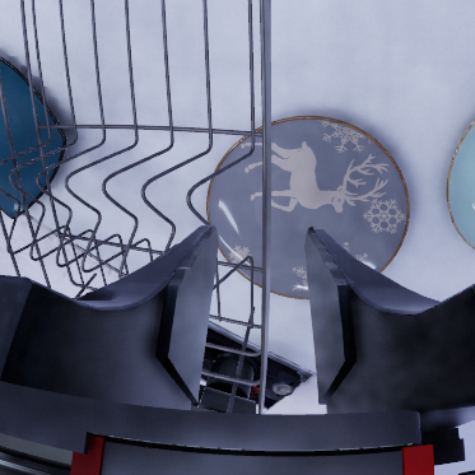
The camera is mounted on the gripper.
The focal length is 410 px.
Question: Ignoring left-right and up-down, how far ahead of the fingers along the gripper's axis is the black wire dish rack at (266,192)?
Answer: Roughly 31 millimetres.

Question: How far would the fingers have to move in a straight line to touch the spot at pixel (294,130)?
Answer: Roughly 254 millimetres.

Question: Within 10 millimetres, is the end effector aimed at the black wire dish rack at (266,192)?
Answer: No.

Question: The spot at pixel (262,7) — depth?
Answer: Roughly 142 millimetres.

